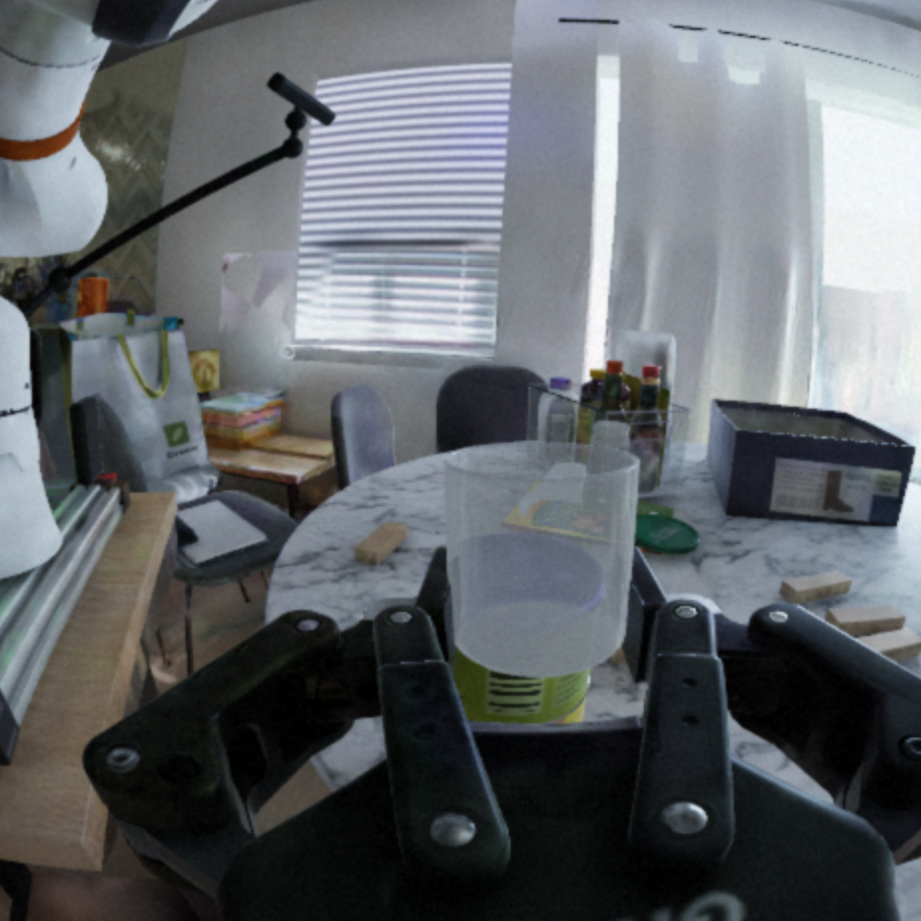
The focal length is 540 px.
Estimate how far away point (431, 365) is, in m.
2.019
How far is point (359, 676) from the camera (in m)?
0.091
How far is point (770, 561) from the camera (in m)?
0.523
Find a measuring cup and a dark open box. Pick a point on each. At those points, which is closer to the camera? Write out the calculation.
Measuring cup: pixel (579, 509), depth: about 10.4 cm
Dark open box: pixel (778, 447), depth: about 63.4 cm
Comparison: 10.4 < 63.4
Answer: measuring cup
